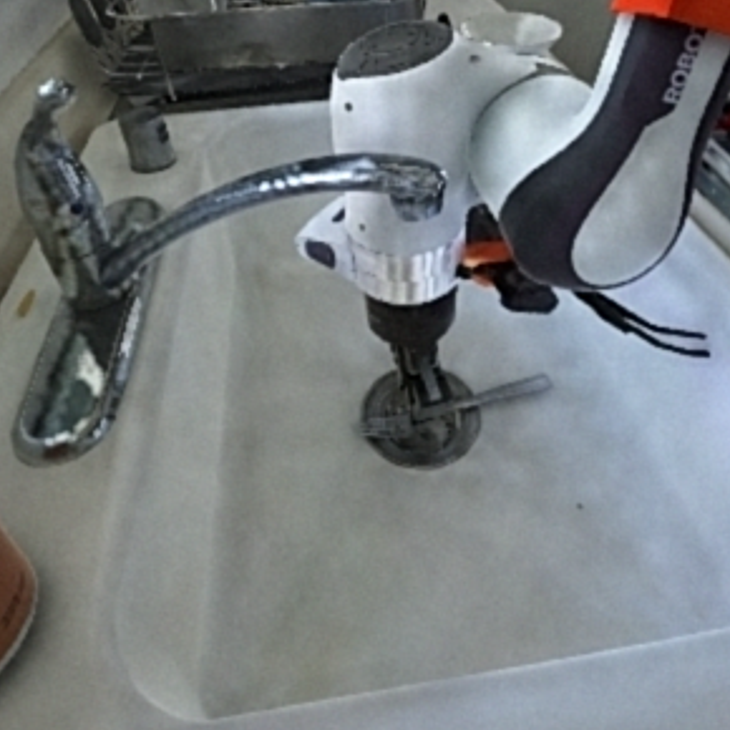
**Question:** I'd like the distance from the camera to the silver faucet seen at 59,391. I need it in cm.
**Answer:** 35.5

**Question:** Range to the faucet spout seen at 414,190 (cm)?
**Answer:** 24.3

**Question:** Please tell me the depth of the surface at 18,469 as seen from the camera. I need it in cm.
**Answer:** 34.0

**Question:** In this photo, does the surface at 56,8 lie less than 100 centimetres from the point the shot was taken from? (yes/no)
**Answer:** yes

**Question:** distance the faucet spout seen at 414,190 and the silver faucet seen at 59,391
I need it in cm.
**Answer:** 25.0

